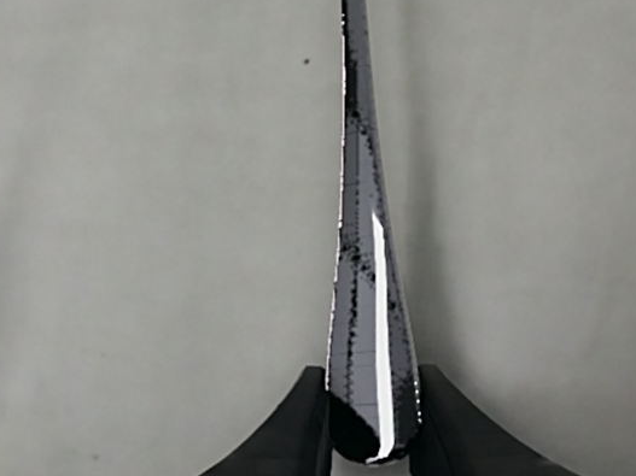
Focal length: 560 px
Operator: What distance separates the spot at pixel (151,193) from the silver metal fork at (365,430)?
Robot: roughly 4.5 inches
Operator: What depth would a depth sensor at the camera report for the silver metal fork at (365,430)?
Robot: I'd estimate 3.9 inches.
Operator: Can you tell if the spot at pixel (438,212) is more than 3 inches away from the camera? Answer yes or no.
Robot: Yes.
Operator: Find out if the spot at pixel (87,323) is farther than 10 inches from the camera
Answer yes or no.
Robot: No.
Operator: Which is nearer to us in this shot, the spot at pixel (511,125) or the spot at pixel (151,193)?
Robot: The spot at pixel (511,125), I think.
